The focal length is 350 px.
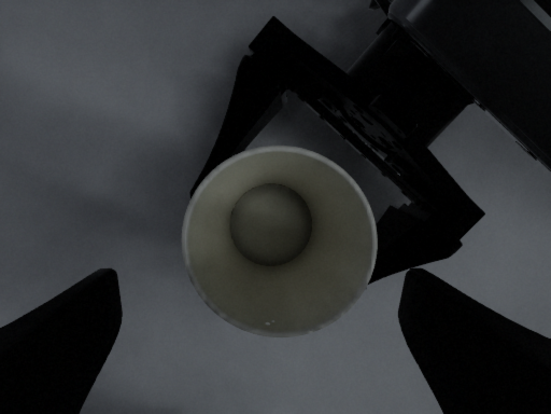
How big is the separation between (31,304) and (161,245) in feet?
0.286

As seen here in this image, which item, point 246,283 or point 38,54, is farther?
point 38,54

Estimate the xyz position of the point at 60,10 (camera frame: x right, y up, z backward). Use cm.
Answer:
(-12.9, 11.8, -20.9)

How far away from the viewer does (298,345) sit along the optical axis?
228mm

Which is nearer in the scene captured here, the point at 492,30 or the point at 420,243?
the point at 492,30

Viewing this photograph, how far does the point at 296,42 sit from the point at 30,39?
0.164 meters

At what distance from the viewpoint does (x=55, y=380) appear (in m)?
0.080

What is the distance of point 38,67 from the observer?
0.209m

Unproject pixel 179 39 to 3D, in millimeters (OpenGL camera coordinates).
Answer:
(-59, 103, -214)

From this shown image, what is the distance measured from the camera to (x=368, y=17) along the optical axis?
0.222 m

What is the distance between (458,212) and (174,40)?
19.2 cm

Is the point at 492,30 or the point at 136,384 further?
the point at 136,384

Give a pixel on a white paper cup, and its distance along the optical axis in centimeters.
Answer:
(279, 271), 20.4 centimeters

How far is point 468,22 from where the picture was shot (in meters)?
0.092

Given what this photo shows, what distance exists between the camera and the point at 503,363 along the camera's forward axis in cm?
7.4

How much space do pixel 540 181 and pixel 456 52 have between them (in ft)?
0.631

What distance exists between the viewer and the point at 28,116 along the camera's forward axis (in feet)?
0.690

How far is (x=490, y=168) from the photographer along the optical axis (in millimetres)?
232
